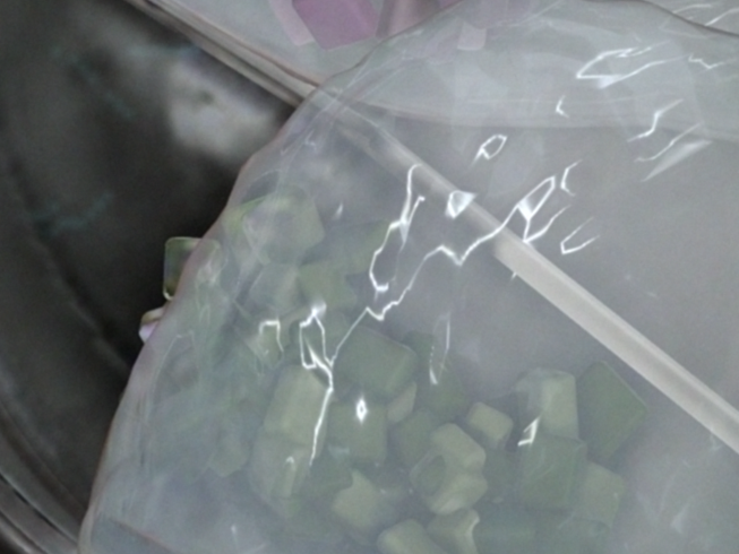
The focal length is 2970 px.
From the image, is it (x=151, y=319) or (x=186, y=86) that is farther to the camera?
(x=186, y=86)

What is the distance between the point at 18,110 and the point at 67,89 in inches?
0.44

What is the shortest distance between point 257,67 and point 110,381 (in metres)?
0.072

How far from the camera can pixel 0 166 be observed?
62.4cm

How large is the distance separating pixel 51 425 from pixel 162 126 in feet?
0.222

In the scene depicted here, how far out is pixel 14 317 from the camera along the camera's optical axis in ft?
2.027

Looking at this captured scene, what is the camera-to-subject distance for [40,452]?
0.610m

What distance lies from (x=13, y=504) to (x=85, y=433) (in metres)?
0.076

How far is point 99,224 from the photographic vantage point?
0.622 m

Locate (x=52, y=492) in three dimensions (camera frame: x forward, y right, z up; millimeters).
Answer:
(604, -65, -44)

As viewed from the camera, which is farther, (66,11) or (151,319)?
(66,11)

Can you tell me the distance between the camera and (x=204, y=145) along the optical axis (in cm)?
62.5

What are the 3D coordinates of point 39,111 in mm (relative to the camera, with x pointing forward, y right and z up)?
(627, -70, 35)

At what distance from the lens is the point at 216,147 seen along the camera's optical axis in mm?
625

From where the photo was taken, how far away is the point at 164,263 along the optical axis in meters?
0.592

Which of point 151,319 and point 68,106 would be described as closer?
point 151,319

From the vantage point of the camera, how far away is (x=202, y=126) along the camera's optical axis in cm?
62.6

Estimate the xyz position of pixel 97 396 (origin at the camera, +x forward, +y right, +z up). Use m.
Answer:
(0.614, -0.056, -0.025)

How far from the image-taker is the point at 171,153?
625 mm
